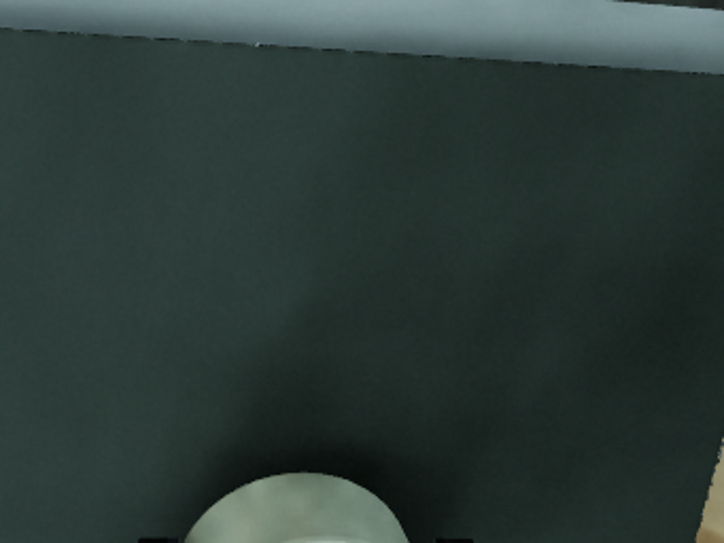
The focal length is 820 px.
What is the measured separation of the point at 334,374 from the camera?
15.1 centimetres

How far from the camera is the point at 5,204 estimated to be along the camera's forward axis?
0.428 feet

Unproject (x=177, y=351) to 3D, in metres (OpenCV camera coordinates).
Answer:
(-0.033, 0.014, 0.144)

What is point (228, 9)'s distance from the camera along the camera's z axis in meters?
0.140

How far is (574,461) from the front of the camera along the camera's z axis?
16.5 cm

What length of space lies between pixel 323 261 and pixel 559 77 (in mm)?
49

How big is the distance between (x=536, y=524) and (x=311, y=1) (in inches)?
4.30

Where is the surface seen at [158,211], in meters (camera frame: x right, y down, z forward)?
(-0.034, -0.010, 0.136)

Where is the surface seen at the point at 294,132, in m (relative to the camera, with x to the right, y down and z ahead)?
(-0.011, -0.023, 0.136)

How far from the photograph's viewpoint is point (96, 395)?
0.469 ft

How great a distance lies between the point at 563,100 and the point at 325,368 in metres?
0.061

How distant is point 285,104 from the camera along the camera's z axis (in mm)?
135

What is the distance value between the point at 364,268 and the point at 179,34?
0.051 meters

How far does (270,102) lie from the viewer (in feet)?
0.441

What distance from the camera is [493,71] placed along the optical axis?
0.459 ft

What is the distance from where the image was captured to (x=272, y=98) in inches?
5.28

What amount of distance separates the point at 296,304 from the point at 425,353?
0.026 metres

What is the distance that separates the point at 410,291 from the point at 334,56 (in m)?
0.043
